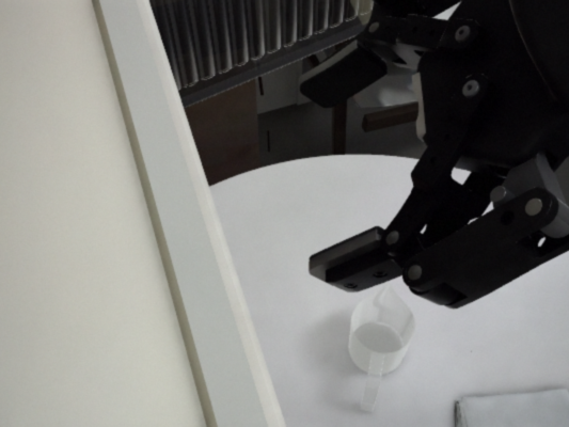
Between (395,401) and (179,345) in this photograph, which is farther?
(395,401)

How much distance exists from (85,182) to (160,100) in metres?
0.026

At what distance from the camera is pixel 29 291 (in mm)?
163

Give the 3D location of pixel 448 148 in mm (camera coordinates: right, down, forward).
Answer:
(57, -22, 269)

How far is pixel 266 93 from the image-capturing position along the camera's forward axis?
2079 millimetres

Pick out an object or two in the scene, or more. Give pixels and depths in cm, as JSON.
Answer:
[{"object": "clear measuring cup", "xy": [375, 332], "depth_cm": 102.7}]

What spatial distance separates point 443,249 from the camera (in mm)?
259

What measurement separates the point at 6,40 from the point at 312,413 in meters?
0.837

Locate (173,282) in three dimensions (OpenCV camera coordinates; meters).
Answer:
(-0.023, 0.014, 0.163)

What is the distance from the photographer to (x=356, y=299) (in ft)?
3.460

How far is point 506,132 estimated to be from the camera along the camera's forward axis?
0.845 feet

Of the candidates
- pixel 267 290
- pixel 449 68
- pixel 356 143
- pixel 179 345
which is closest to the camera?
pixel 179 345

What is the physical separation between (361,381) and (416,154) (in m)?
1.168

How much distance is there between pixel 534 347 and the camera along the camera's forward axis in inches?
40.09

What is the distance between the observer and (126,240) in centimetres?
17.0

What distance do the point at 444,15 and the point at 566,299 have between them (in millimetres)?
757

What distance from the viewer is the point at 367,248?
0.288m

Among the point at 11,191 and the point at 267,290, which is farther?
the point at 267,290
